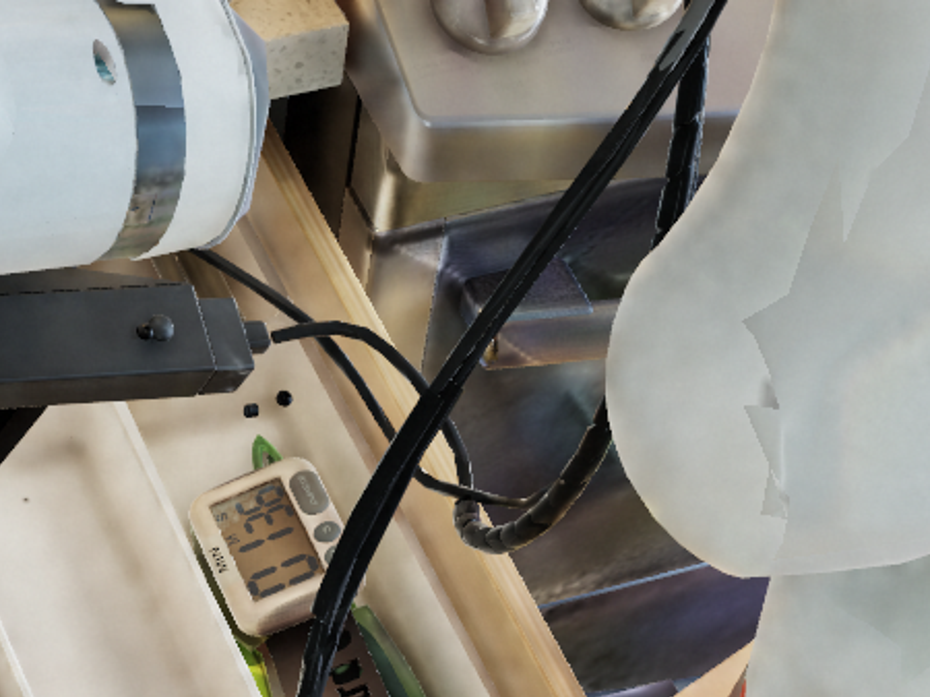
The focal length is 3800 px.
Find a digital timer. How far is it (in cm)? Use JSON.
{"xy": [259, 522], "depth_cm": 166.5}
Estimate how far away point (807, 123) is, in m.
1.005
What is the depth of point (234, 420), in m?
1.732
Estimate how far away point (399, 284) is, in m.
1.756
